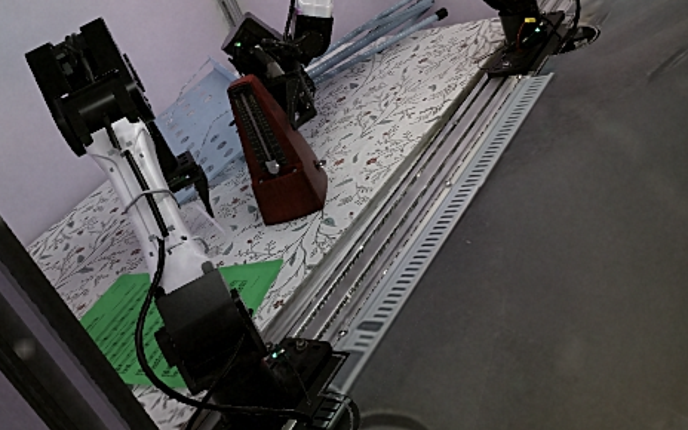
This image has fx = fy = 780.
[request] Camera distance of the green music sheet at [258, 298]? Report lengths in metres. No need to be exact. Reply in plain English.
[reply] Its depth is about 0.97 metres.
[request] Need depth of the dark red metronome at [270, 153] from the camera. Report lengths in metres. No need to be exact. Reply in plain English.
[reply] Depth: 1.09 metres.
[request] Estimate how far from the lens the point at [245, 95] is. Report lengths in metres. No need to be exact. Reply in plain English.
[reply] The camera is 1.06 metres from the point at [245, 95].
